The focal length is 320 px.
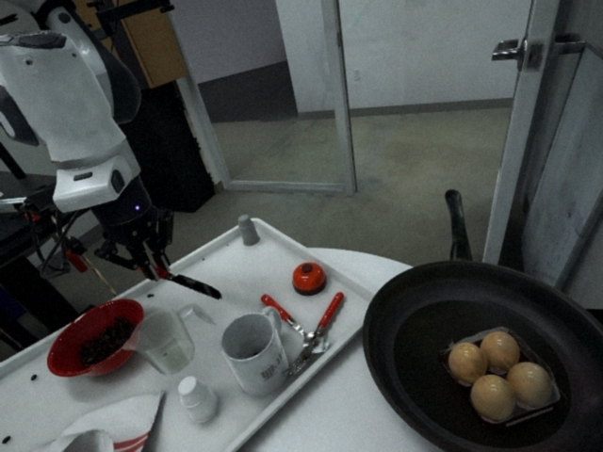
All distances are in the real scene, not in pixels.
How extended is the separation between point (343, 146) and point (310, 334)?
5.628 feet

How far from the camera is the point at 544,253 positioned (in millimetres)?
1220

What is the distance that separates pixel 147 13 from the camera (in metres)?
1.816

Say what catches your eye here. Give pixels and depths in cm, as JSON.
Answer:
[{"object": "red bowl", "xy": [66, 347], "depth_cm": 57.8}, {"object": "white mug", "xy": [246, 366], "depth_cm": 43.0}, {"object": "grey shaker", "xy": [247, 226], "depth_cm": 76.5}, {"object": "red-orange dome", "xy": [303, 273], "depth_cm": 61.8}, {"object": "egg carton", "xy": [497, 397], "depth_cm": 35.6}, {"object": "clear measuring jug", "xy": [167, 329], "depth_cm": 56.5}]

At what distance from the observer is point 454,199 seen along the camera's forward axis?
0.656 m

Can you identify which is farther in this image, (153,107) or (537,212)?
(153,107)

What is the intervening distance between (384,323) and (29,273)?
2.682 ft

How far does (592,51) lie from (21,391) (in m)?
1.740

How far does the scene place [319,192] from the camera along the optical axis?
238.5cm

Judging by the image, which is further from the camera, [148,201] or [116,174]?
[148,201]

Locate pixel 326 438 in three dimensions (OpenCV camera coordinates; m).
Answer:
(0.033, 0.282, 0.420)

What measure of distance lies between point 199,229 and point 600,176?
2140mm

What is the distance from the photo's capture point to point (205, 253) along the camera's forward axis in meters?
0.784

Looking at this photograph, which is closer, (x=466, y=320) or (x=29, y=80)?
(x=29, y=80)

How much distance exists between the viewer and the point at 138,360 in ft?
1.880

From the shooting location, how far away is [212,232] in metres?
2.248

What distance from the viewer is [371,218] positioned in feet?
6.633

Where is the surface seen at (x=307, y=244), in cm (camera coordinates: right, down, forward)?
(3.7, 11.2, 193.3)
